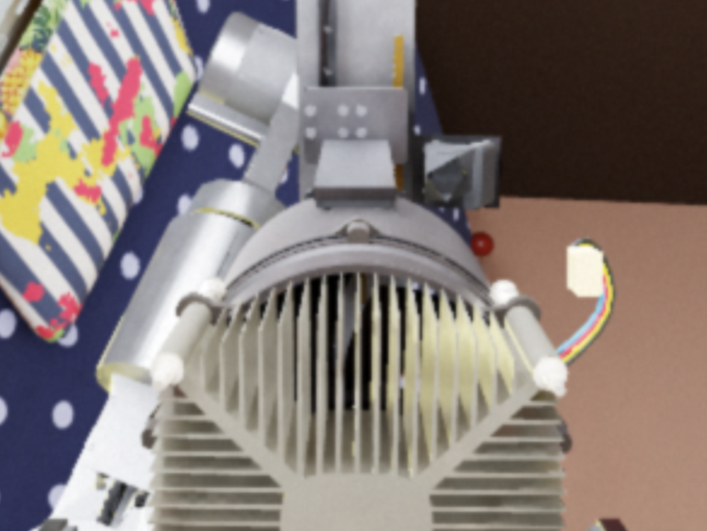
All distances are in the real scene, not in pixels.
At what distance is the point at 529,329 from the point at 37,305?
103.3 centimetres

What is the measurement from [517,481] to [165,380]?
0.239 ft

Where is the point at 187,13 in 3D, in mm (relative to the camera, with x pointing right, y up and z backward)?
(-235, 354, -1479)

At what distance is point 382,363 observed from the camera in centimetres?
24.6

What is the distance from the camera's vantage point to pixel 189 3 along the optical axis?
1483mm

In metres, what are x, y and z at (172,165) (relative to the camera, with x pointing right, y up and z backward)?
(-0.254, 0.139, -1.454)

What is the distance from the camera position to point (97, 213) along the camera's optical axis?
4.031 feet

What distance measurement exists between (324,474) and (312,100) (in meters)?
0.206

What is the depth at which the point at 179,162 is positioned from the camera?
1.467 m

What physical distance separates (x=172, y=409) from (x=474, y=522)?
2.50 inches

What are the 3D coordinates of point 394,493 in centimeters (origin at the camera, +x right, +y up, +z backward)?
(0.8, -4.5, -19.9)

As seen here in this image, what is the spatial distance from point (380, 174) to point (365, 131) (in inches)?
2.72

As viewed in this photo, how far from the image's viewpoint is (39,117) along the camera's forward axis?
113.0 cm

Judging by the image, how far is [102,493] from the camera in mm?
466

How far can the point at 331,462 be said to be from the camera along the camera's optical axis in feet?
0.666

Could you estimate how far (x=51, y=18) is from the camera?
3.741ft

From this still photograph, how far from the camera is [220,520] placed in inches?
7.92
